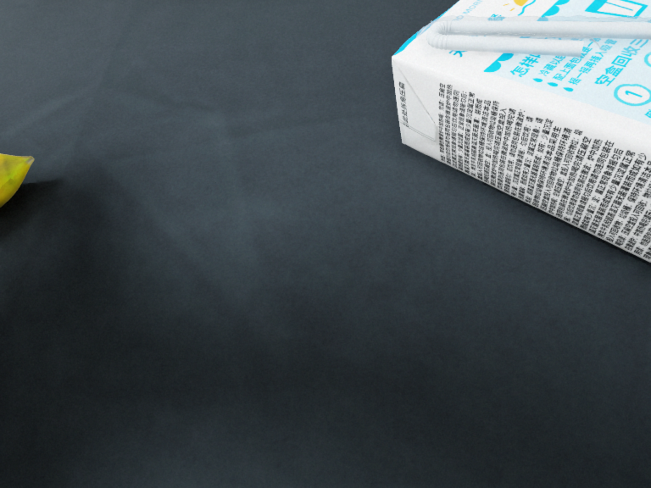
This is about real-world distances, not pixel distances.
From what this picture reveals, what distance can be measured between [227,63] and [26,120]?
11.6 cm

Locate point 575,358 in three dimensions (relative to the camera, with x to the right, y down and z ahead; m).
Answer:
(0.068, 0.031, 0.120)

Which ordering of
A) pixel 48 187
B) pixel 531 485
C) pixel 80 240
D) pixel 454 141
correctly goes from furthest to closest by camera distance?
pixel 48 187 > pixel 80 240 > pixel 454 141 > pixel 531 485

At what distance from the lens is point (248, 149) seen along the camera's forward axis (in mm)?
193

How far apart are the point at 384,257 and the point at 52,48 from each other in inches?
10.60

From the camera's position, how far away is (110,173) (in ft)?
0.665

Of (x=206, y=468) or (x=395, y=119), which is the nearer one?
(x=206, y=468)

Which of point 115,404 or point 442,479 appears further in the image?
point 115,404

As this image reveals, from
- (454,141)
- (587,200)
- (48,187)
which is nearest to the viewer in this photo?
(587,200)

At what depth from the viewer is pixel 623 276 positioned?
0.426 feet

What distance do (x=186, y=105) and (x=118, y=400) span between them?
0.143 m

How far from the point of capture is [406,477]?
0.113 meters

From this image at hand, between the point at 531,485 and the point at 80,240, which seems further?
the point at 80,240

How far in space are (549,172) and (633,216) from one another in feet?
0.080

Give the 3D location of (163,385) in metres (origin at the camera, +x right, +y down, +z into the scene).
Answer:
(-0.051, 0.045, 0.140)

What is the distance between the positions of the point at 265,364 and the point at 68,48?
258 mm

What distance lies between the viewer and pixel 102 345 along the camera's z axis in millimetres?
153

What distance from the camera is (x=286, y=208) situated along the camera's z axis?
17.0 cm

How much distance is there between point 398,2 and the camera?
23.3 cm

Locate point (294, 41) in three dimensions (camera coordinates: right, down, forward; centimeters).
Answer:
(-1.6, -10.6, 23.2)

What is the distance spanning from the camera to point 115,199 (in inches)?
7.57

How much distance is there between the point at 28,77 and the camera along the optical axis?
0.880 ft

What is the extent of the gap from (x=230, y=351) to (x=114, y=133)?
0.459 ft
